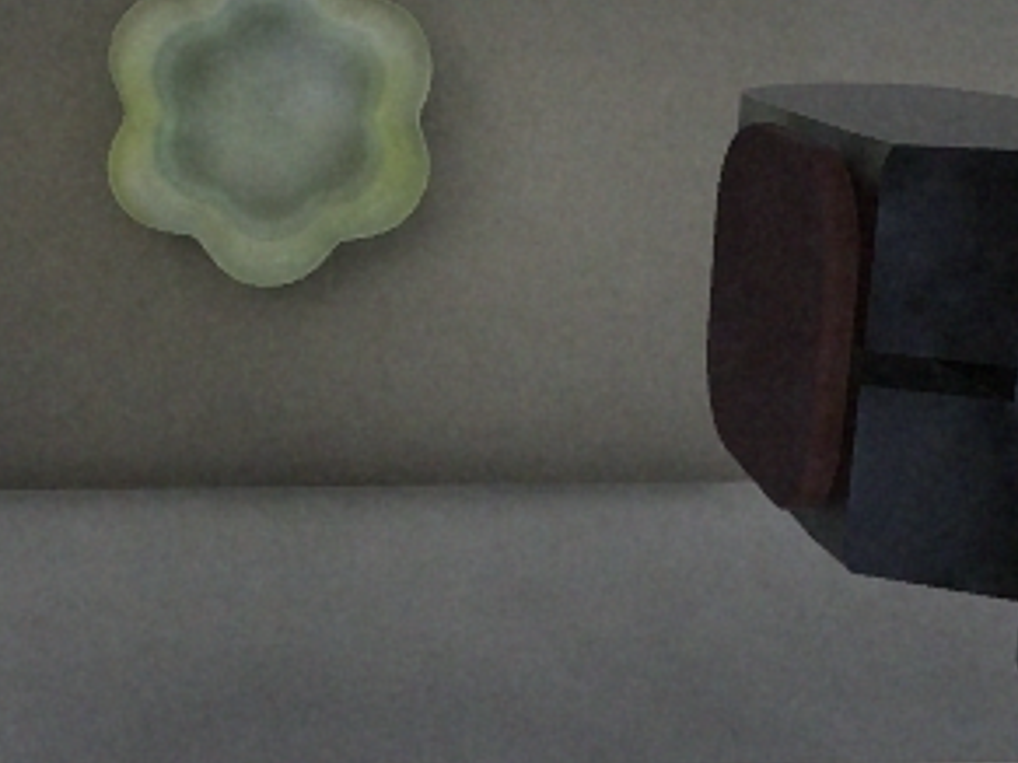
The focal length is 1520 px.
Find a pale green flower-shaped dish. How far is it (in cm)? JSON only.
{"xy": [229, 138], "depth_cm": 24.5}
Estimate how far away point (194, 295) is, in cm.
26.5
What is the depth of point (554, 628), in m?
0.20
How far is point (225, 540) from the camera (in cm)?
23.9
